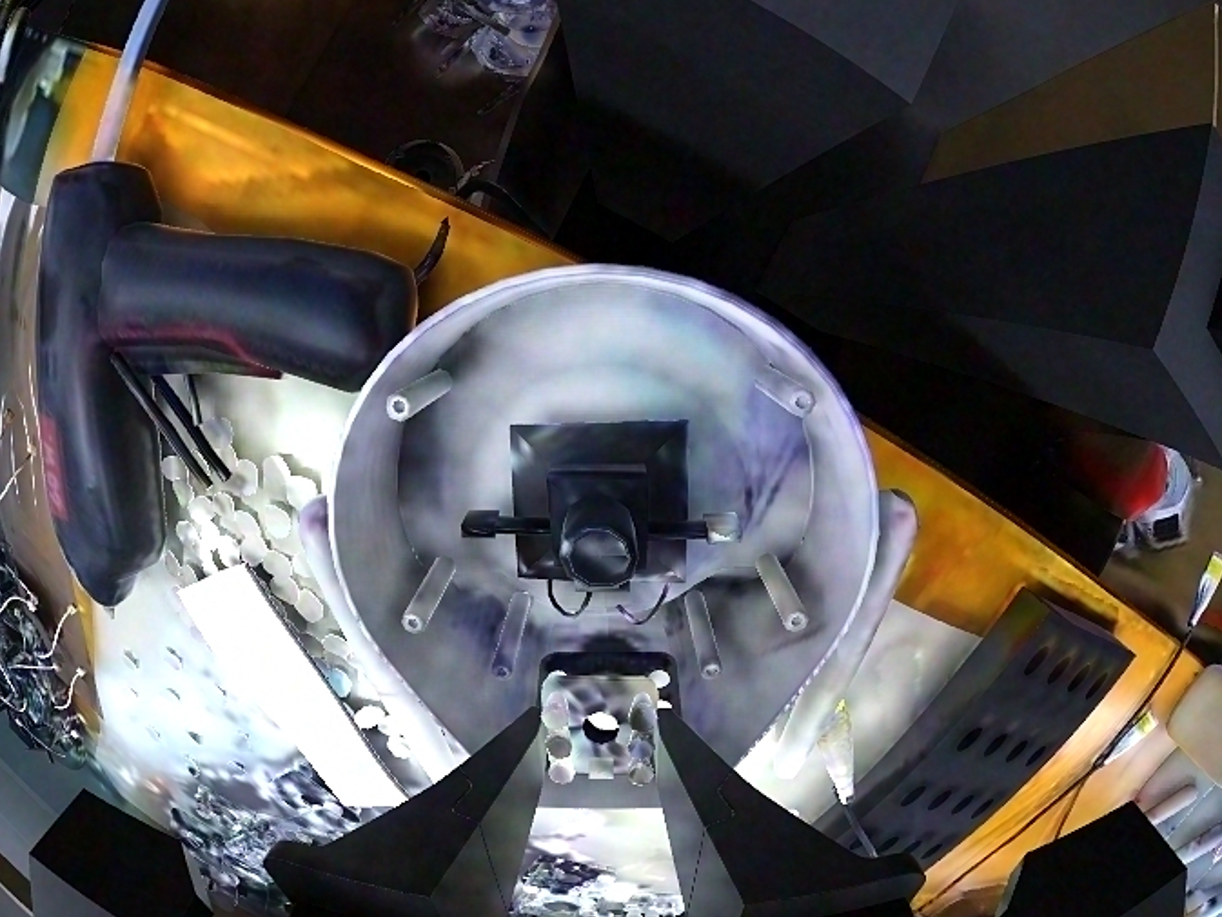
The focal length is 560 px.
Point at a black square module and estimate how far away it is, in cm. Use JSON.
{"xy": [629, 507], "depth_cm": 11.8}
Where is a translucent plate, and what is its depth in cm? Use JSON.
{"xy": [571, 694], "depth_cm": 12.0}
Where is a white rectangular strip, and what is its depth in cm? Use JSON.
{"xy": [249, 631], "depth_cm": 17.8}
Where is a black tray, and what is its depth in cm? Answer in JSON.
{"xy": [988, 739], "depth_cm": 17.9}
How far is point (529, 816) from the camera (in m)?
0.098
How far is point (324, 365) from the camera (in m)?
0.134
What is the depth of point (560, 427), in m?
0.125
